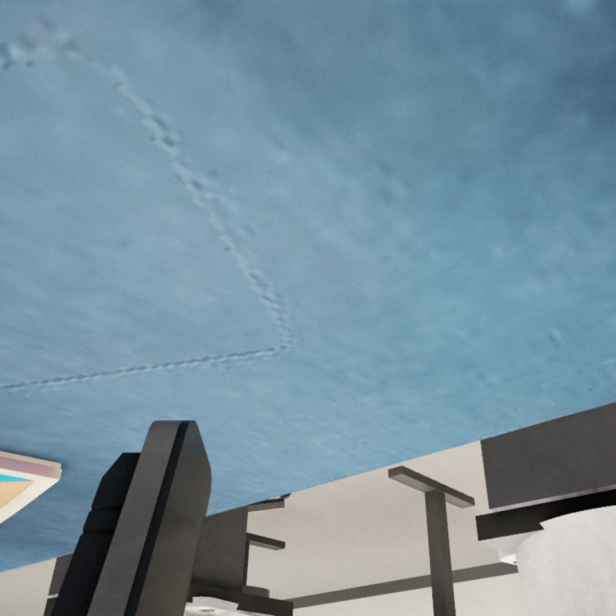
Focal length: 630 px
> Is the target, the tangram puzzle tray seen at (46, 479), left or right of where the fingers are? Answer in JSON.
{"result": "left"}
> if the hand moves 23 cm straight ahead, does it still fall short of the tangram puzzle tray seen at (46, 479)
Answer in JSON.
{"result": false}
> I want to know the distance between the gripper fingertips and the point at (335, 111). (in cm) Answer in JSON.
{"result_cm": 7.6}
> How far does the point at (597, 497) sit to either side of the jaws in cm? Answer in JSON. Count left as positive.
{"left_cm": -13.5}
